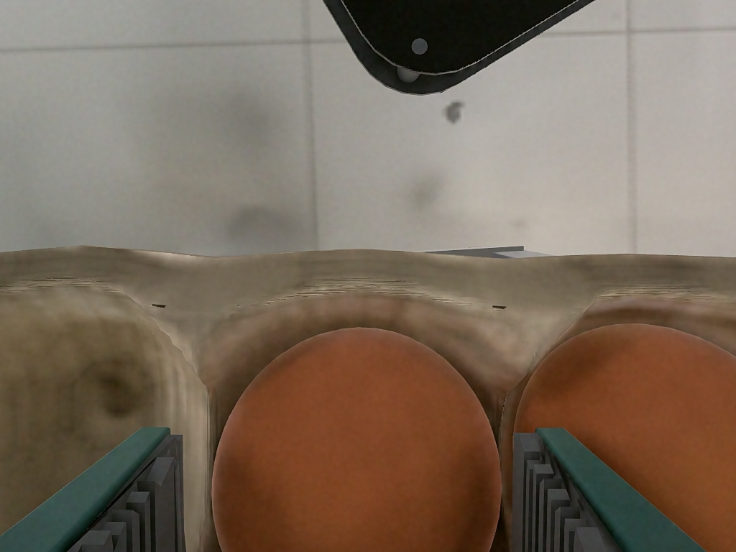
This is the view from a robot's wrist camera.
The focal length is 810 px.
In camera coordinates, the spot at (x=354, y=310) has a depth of fifteen centimetres.
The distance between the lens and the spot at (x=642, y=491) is eleven centimetres.
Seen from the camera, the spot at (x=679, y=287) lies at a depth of fourteen centimetres.
